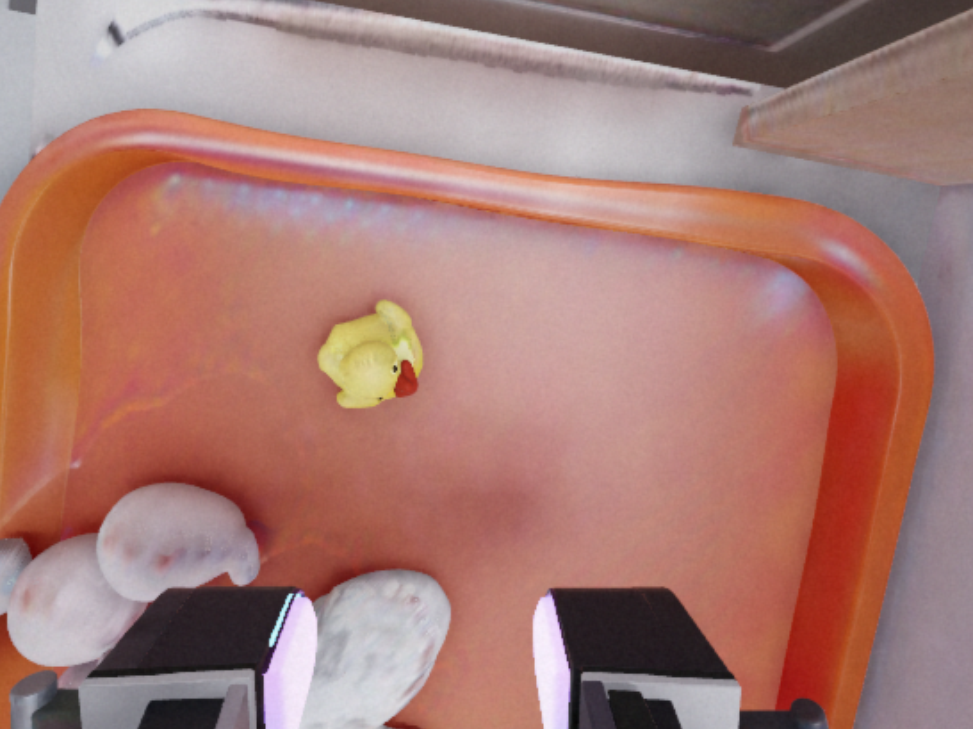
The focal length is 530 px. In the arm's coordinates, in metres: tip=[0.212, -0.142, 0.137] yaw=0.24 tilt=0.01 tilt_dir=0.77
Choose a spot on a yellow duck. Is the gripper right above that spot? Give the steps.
Yellow duck: pixel (367, 353)
Spot straight below the gripper: (432, 488)
Gap right in the picture ~ -0.017 m
Gap up in the picture ~ 0.054 m
Picture right, in the arm's axes = (cos(yaw), sin(yaw)) = (cos(0.24), sin(0.24)) = (0.971, 0.238)
Picture up, in the arm's axes = (-sin(yaw), cos(yaw)) = (-0.238, 0.971)
Move = gap right * picture right + gap up * picture up = -0.017 * (0.971, 0.238) + 0.054 * (-0.238, 0.971) = (-0.029, 0.048) m
New position = tip + move = (0.212, -0.142) + (-0.029, 0.048) = (0.183, -0.094) m
Distance to move = sqrt((-0.029)**2 + 0.048**2) = 0.056 m
Lined up (within 0.02 m)? 0.056 >= 0.02, so no
